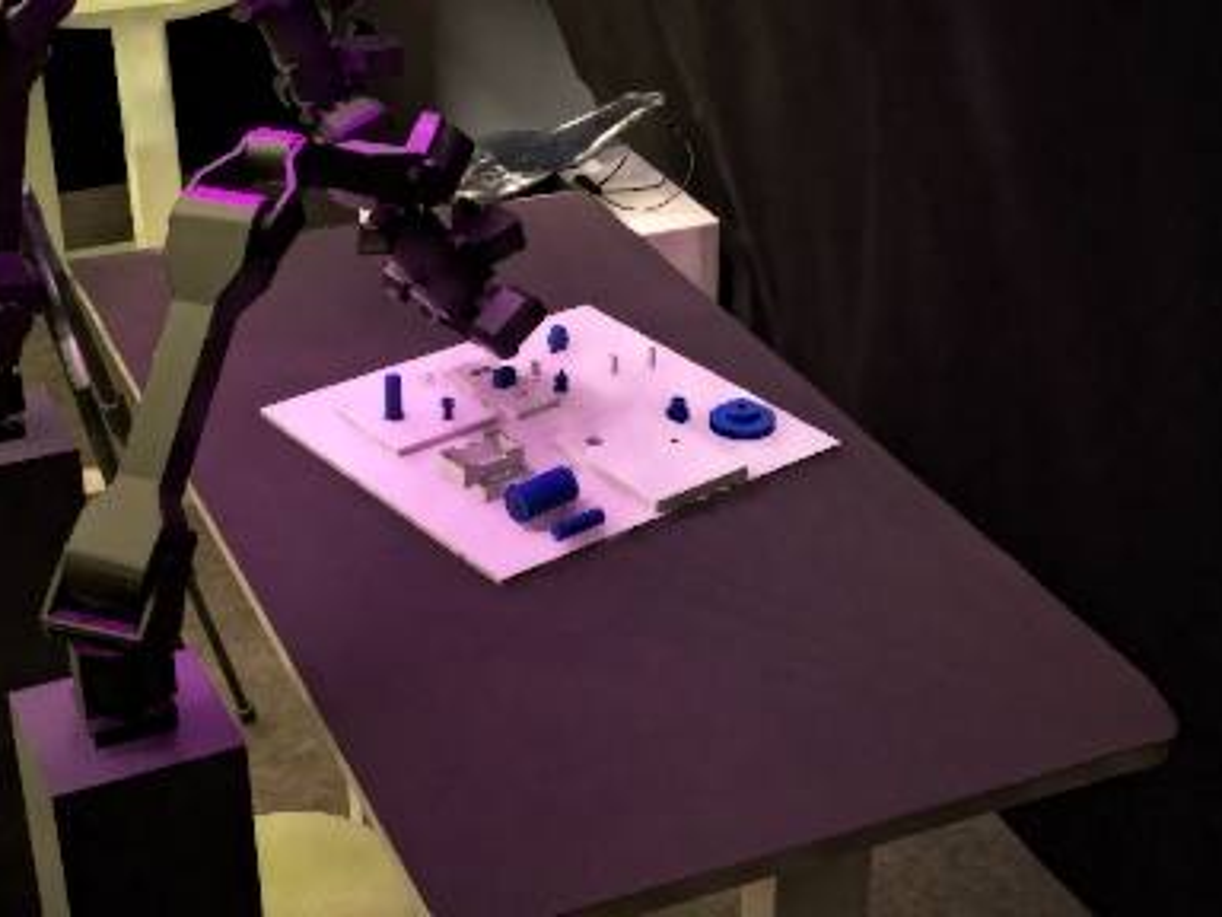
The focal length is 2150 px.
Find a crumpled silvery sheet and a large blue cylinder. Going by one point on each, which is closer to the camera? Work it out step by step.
Crumpled silvery sheet: at (577, 141), depth ≈ 303.0 cm
Large blue cylinder: at (536, 495), depth ≈ 182.4 cm
Comparison: 182.4 < 303.0
Closer to the camera: large blue cylinder
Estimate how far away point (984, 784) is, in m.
1.544
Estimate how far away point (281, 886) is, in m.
2.258
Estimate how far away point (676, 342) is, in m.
2.173
